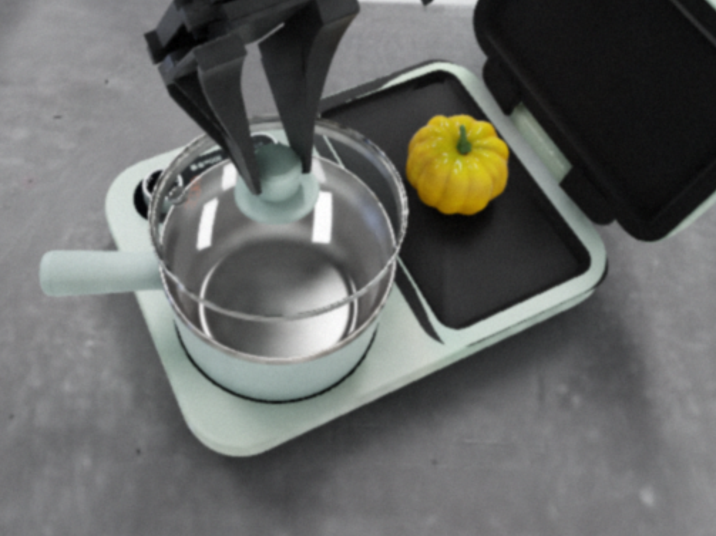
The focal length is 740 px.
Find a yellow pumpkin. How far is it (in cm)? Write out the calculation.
Location: (477, 162)
Edge pixels: (407, 164), (506, 164)
Span in pixels = 506 − 407 = 99 px
Real span ≈ 7.7 cm
Depth = focal length × real span ÷ span in pixels = 740 × 7.7 ÷ 99 = 57.6 cm
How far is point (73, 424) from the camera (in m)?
0.565
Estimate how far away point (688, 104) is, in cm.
49.9
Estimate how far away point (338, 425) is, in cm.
57.0
